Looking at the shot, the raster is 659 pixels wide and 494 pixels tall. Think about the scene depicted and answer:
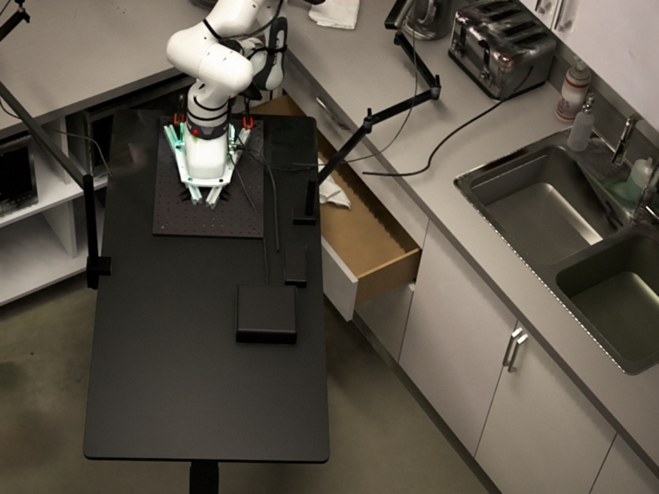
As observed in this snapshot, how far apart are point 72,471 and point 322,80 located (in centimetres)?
144.7

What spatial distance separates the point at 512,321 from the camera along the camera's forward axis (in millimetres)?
3802

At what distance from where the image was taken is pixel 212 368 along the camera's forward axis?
3.530 meters

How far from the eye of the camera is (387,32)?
171.56 inches

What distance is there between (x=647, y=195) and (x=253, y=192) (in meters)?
1.110

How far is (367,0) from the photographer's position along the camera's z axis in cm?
444.8

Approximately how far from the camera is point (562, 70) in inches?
164.93

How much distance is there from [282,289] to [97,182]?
1.031 metres

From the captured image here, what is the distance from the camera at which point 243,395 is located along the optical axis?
11.432ft

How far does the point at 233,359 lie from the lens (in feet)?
11.660

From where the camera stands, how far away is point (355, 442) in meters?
4.456

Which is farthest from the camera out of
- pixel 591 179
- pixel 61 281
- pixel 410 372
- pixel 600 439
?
pixel 61 281

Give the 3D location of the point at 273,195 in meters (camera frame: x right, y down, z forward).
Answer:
(-0.161, -0.148, 3.931)

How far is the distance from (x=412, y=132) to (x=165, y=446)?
1.270 meters

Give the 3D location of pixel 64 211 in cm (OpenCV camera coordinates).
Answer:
(-87.1, -11.5, 452.2)

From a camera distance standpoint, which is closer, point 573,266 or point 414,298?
point 573,266

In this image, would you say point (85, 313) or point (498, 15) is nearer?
point (498, 15)

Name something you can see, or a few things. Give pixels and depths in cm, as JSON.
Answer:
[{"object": "bottle", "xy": [578, 73], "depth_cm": 403.0}, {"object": "soap dispenser", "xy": [580, 142], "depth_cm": 405.1}]
